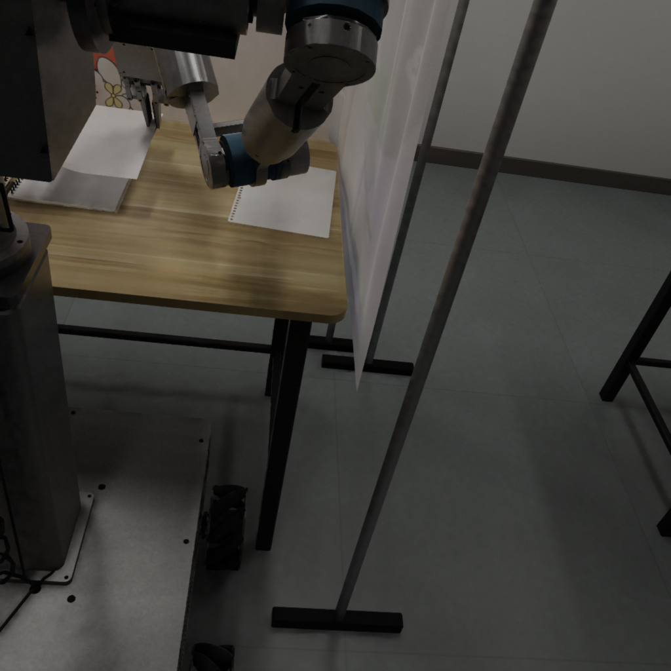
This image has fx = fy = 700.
(1) How far into the scene is the beige notebook cover at (15, 185), counting from the camera?
[1] 71.7 cm
[2] 119.7 cm
Solution: 2
(2) How far away does the spot at (414, 558) sit from the point where this was shot?
[1] 238.9 cm
[2] 164.5 cm
Solution: 2
(3) Which would the camera see as farther away: the spot at (470, 331) or the spot at (2, 413)?
[1] the spot at (2, 413)
[2] the spot at (470, 331)
Solution: 2
(4) Which sits further from the lens, the spot at (181, 258) or the spot at (50, 313)?
[1] the spot at (181, 258)
[2] the spot at (50, 313)
Solution: 1
(5) Ranking the spot at (40, 493) and the spot at (458, 627) by distance from the camera, which comes out farther?
[1] the spot at (40, 493)
[2] the spot at (458, 627)
Solution: 2
(6) Please compute the straight-line distance between the spot at (470, 331) and the spot at (40, 493).
[1] 551.5 cm
[2] 297.4 cm
[3] 160.4 cm
Solution: 3
